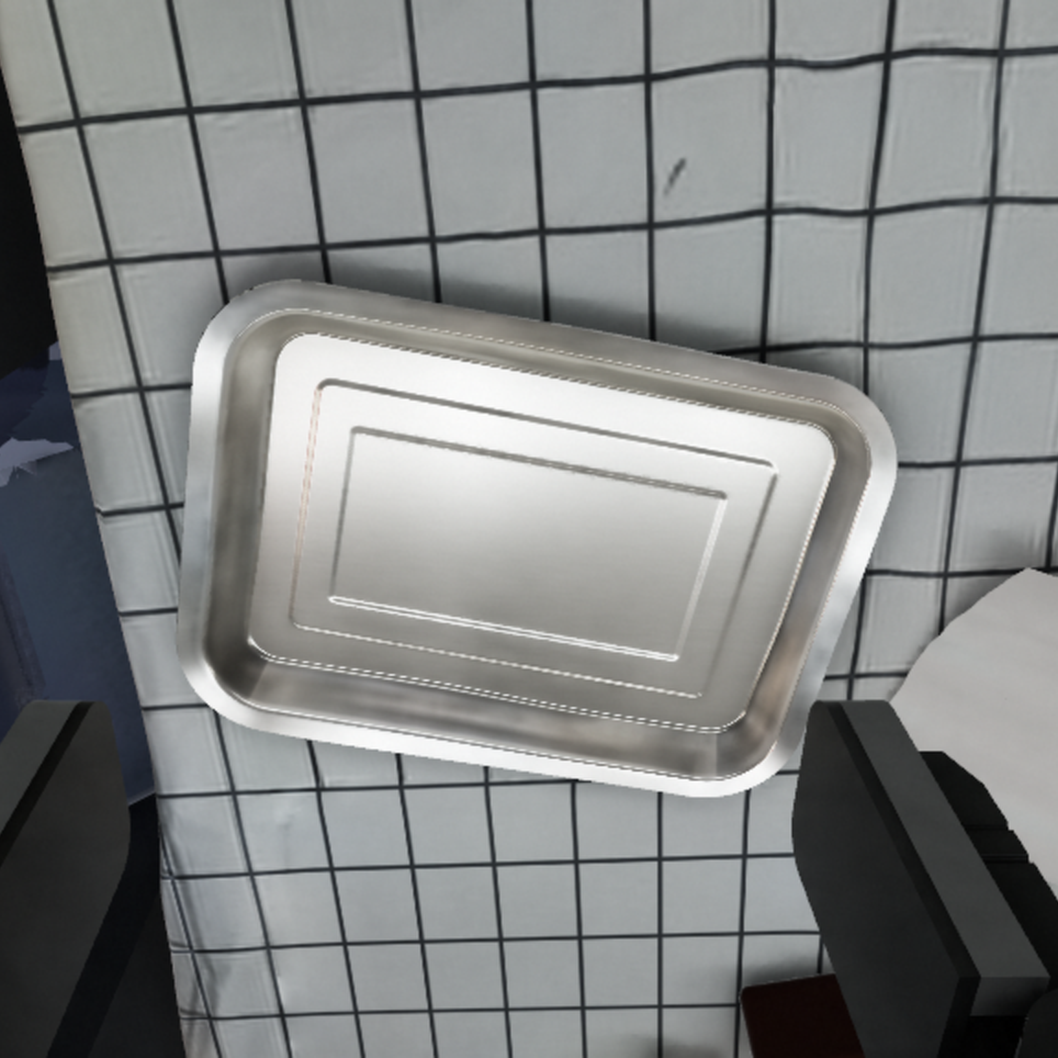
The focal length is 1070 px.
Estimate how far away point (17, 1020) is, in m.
0.091
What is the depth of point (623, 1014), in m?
0.536
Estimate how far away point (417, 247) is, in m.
0.377
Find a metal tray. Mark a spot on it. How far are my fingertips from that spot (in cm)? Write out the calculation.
Where the fingertips would meet: at (460, 757), depth ≈ 11.7 cm
Metal tray: at (619, 546), depth ≈ 42.2 cm
Forward = object depth - fingertip depth = 42.2 - 11.7 = 30.5 cm
Right of the fingertips ≈ 5.6 cm
Down from the fingertips ≈ -1.8 cm
Straight-line distance = √(forward² + right² + down²) = √(30.5² + 5.6² + (-1.8)²) = 31.1 cm
